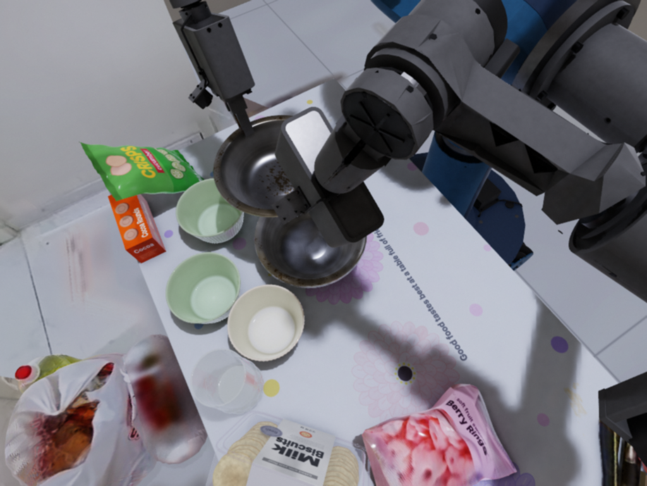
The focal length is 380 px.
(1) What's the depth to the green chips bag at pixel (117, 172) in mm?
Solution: 618
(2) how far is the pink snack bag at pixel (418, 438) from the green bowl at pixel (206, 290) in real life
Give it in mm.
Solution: 397
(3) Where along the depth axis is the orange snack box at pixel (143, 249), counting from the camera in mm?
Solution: 649
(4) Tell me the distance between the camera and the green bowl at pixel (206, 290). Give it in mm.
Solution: 638
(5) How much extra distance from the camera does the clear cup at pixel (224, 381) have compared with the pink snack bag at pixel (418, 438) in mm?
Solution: 106
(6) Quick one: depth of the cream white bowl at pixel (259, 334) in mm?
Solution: 600
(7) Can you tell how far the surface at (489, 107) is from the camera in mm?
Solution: 214
